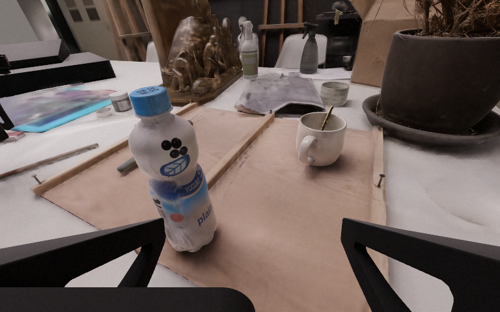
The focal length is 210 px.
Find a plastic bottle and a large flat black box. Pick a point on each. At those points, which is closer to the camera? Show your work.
Plastic bottle: pixel (174, 173), depth ≈ 19.7 cm
Large flat black box: pixel (86, 71), depth ≈ 106.4 cm
Compare the depths: 19.7 < 106.4
Closer: plastic bottle
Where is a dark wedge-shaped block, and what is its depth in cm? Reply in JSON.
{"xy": [38, 50], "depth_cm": 112.5}
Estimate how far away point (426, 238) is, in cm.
6.6
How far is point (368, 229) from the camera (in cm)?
9.1
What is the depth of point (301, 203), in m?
0.334
